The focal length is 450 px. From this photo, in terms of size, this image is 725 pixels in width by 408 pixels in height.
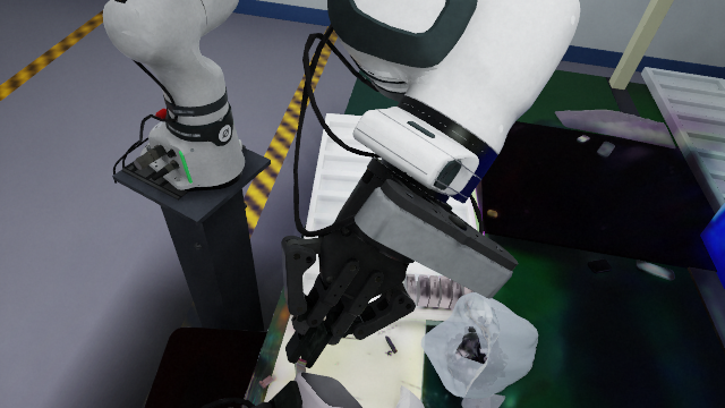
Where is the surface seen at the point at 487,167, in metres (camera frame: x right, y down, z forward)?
(0.095, -0.028, 0.340)

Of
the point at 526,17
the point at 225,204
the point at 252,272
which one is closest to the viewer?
the point at 526,17

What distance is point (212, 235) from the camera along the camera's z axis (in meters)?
1.040

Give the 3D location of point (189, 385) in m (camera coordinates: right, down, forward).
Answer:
(-0.406, 0.427, 1.057)

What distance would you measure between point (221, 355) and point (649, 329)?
0.930 m

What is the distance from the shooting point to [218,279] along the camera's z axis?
114.1 cm

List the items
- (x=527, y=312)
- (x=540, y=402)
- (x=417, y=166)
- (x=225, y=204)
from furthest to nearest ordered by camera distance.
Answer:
1. (x=225, y=204)
2. (x=527, y=312)
3. (x=540, y=402)
4. (x=417, y=166)

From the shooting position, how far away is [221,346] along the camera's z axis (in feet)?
3.714

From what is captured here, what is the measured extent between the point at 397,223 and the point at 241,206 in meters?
0.893

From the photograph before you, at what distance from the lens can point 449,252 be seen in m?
0.286

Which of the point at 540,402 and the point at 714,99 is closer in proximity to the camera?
the point at 540,402

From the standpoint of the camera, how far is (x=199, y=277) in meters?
1.185

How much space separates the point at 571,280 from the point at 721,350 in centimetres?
26.1

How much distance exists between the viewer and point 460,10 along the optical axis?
1.001ft

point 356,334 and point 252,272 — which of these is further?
point 252,272

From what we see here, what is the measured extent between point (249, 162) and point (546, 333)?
698mm

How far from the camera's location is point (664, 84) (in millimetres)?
1406

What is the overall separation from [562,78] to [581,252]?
2.399 feet

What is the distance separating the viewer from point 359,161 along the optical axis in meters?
1.054

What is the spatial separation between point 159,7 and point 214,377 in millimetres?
821

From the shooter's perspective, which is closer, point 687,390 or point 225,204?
point 687,390

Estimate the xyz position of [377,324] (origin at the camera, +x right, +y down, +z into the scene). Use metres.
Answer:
(0.013, 0.104, 0.389)

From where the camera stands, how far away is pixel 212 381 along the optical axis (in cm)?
106.9
